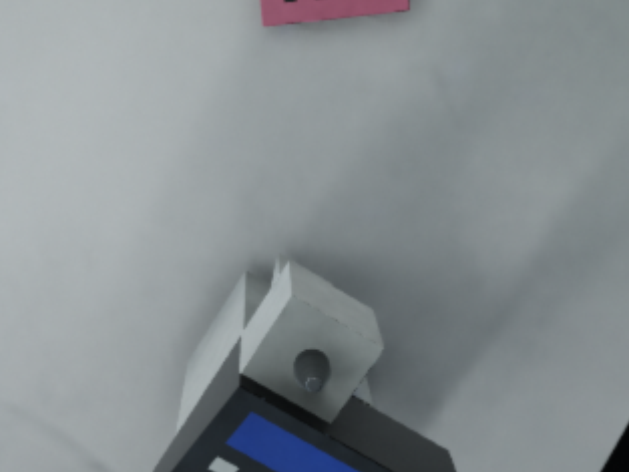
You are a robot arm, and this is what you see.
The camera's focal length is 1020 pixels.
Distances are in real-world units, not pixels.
measured distance the spot at pixel (531, 432) to the spot at pixel (5, 63) ... 16.5cm.
Distance (the spot at pixel (497, 300), the spot at pixel (533, 79)) ... 5.6cm.
the spot at pixel (421, 346) camera depth ... 26.6cm.
